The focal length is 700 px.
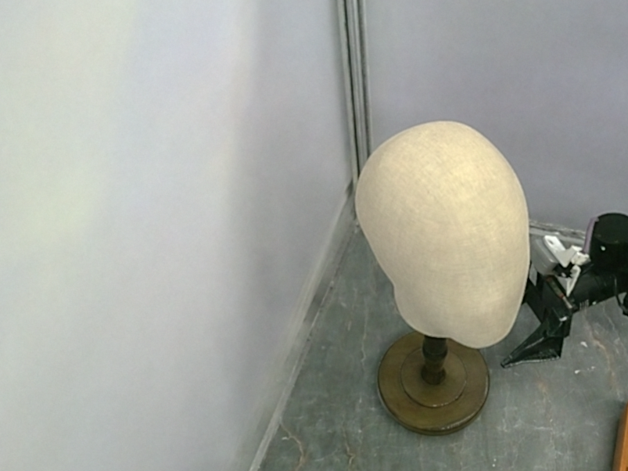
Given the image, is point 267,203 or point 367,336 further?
point 367,336

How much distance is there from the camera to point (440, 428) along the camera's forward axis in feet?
3.019

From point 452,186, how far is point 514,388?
46.7 cm

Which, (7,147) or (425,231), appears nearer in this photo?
(7,147)

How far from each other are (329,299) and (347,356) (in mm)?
118

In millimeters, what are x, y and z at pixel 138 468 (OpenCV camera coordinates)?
(-176, 235, 731)

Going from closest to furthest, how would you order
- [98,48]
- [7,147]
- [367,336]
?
[7,147] → [98,48] → [367,336]

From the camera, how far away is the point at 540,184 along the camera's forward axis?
1.135 metres

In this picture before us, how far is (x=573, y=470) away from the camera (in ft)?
2.902

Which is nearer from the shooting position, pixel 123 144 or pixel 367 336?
pixel 123 144

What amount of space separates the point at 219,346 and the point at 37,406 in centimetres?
32.2

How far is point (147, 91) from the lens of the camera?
1.937 feet

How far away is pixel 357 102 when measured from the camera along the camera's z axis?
1.068 metres

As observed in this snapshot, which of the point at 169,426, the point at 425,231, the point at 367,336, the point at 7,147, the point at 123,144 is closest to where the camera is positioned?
the point at 7,147

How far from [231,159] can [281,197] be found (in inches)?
7.13

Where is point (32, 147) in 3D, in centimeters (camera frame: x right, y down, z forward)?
(-18.4, -5.8, 47.9)

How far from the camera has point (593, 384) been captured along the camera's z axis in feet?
3.129

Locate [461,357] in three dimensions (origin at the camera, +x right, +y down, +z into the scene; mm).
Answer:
(211, 175, 980)

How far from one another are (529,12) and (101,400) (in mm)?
699

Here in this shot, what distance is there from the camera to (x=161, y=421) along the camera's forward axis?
75.8 cm

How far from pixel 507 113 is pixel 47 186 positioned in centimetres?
74.0

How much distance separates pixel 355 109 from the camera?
1085 millimetres

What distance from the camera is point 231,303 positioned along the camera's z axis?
0.867 m
